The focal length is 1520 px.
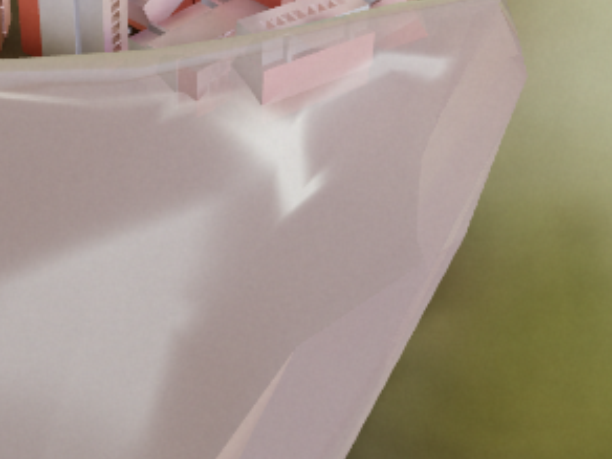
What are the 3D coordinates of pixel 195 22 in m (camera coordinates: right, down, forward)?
(-0.025, -0.047, 0.345)

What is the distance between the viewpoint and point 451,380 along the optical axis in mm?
280

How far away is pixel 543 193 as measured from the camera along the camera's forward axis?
325 millimetres

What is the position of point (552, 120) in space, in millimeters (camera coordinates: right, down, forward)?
(56, -25, 347)

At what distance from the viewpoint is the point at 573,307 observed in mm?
297

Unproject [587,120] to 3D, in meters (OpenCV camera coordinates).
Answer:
(0.065, -0.025, 0.347)

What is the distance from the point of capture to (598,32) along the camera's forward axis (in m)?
0.378

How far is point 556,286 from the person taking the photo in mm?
302

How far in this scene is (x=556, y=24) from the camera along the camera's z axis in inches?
14.94

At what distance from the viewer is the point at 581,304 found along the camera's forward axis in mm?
298

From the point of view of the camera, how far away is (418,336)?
288mm

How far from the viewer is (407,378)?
280 mm
